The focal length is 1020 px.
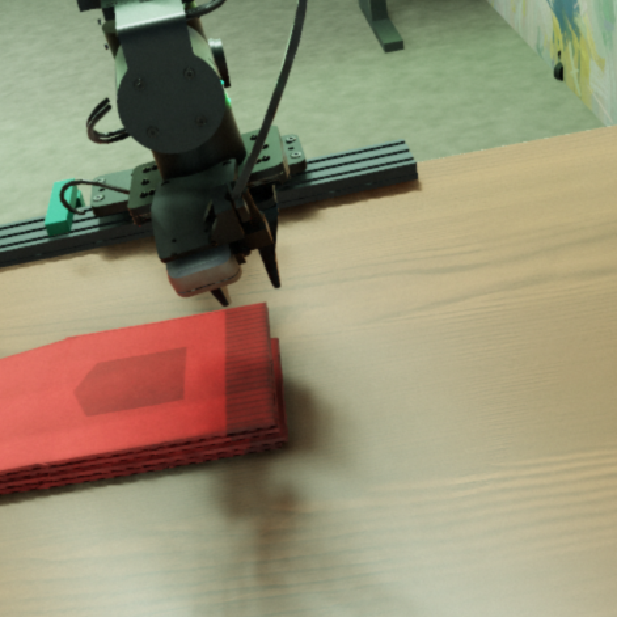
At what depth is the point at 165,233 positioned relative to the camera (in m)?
0.60

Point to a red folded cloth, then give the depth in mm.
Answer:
(138, 426), 676 mm

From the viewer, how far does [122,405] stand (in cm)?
69.9

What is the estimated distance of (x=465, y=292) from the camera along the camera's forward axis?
2.571 feet

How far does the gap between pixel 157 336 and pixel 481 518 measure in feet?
0.99

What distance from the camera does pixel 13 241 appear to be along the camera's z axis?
0.96 meters

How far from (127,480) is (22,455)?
0.07m

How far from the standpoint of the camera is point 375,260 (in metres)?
0.85

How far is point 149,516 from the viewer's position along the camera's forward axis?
625 mm

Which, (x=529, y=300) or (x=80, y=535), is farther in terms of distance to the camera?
(x=529, y=300)

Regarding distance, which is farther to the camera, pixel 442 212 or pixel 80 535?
pixel 442 212

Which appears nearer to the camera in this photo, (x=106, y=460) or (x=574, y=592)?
(x=574, y=592)

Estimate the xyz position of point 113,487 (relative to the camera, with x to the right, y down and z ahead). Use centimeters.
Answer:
(-12.5, 11.4, 65.4)

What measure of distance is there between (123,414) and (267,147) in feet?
0.67

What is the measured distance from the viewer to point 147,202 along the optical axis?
64.1cm

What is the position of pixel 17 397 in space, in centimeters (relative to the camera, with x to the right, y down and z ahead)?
(-20.6, 6.3, 72.7)

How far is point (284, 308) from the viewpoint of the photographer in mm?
807

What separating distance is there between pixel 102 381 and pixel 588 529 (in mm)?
349
